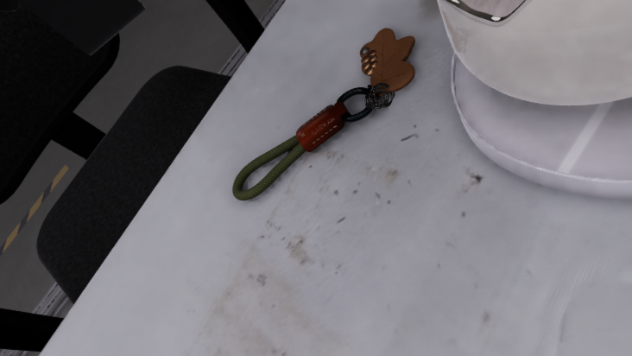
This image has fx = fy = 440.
1. How far does the camera sit from the surface at (103, 193)? In mm, please. Just the number.
802
2. Tell me the distance from the camera to the keychain at (387, 63). In mm, please. Just the number.
311
3. Which is closest to the camera between the surface at (185, 105) and the surface at (527, 132)?
surface at (527, 132)
4. Tell me the distance from the camera to the surface at (13, 133). In mm, please. Just the number.
828
5. The surface at (611, 41) — depth? In mm, please. Just the number.
150
6. Okay, the surface at (91, 74) versus the surface at (548, 7): which one's closer to the camera?
surface at (548, 7)
7. Length of the straight line joining the surface at (13, 133) and the keychain at (387, 63)? In mm, please. Just the number.
809
